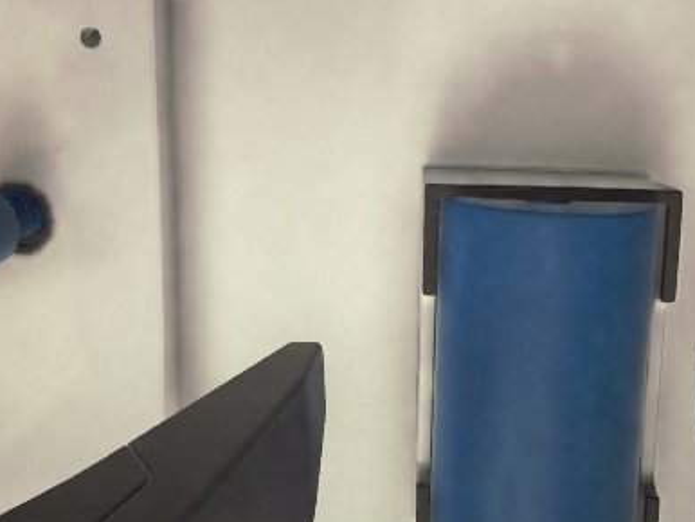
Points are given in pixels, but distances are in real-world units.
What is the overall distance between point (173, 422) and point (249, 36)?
84 millimetres

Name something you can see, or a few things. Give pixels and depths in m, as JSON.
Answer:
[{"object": "large blue cylinder", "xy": [526, 281], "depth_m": 0.118}]

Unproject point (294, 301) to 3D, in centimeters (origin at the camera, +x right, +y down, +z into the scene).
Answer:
(-0.9, 0.7, 15.5)

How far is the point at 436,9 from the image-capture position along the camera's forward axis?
0.14 metres

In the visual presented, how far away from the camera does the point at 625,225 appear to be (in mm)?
117

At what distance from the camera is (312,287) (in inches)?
6.08

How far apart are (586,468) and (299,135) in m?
0.07

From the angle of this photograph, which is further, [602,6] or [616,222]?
[602,6]

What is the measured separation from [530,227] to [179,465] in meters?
0.06

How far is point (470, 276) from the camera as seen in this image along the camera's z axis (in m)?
0.12

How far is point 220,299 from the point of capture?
0.514ft

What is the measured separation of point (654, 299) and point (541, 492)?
35 millimetres

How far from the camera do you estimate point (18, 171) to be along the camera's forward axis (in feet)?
0.48

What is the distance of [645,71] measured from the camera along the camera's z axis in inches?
5.55

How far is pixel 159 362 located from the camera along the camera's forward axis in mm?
151

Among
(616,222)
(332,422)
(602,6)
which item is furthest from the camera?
(332,422)

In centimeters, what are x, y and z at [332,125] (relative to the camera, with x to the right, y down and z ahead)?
(-0.3, -2.3, 14.8)

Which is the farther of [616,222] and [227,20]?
[227,20]
